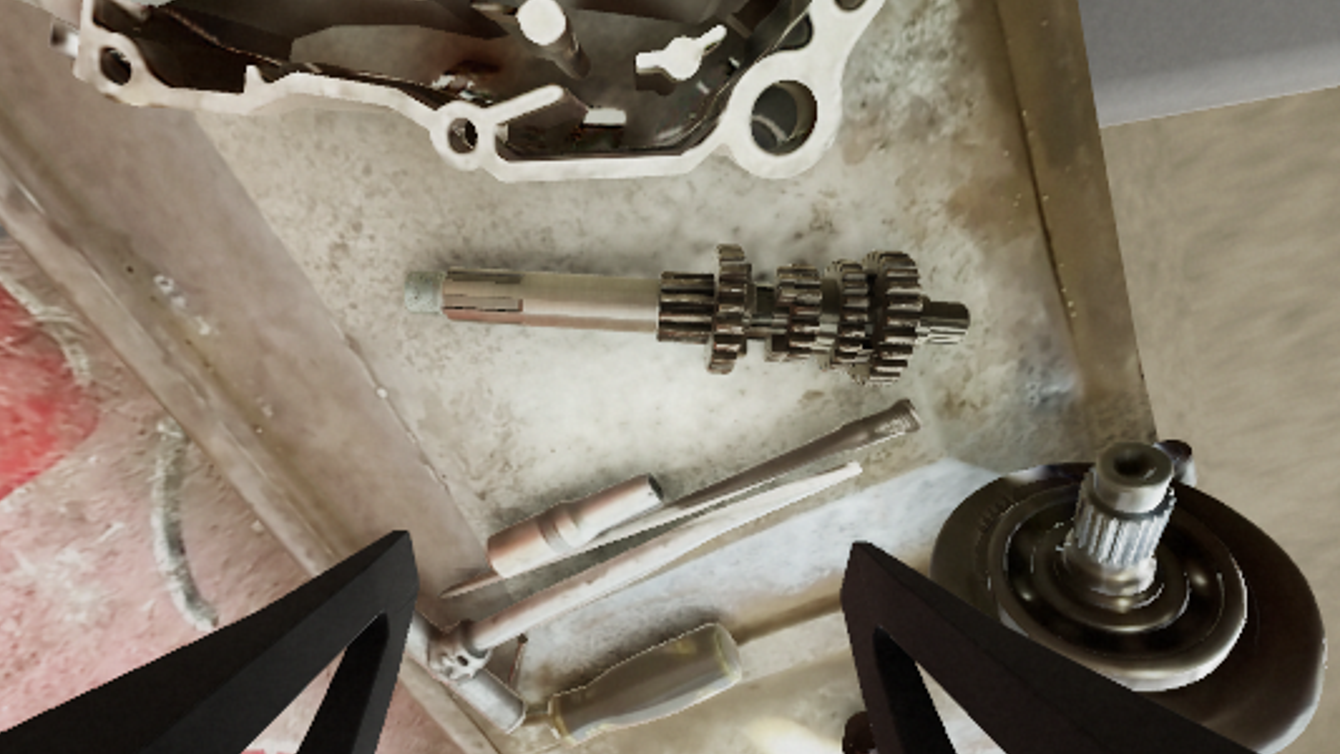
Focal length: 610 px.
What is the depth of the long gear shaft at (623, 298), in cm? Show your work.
True span ≈ 20.8 cm
Endpoints: (405, 282), (969, 325)
Span in pixels = sqrt((969 - 405)^2 + (325 - 282)^2) = 566 px
Depth = focal length * true span / span in pixels = 610 * 20.8 / 566 = 22.4 cm
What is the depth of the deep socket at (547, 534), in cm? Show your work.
True span ≈ 8.8 cm
Endpoints: (487, 563), (658, 483)
Span in pixels = sqrt((658 - 487)^2 + (563 - 483)^2) = 189 px
Depth = focal length * true span / span in pixels = 610 * 8.8 / 189 = 28.4 cm
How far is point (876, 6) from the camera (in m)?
0.116
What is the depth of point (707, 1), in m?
0.161
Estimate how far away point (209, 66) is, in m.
0.151
